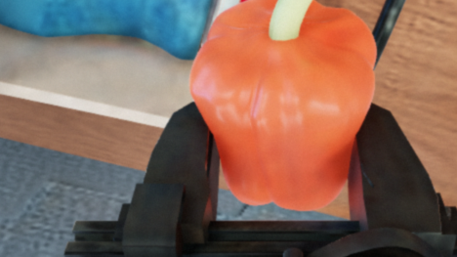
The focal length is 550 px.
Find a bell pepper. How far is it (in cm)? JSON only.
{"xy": [271, 118], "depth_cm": 13.0}
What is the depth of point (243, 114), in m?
0.13
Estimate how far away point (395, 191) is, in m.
0.13
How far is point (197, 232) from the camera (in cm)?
12.5
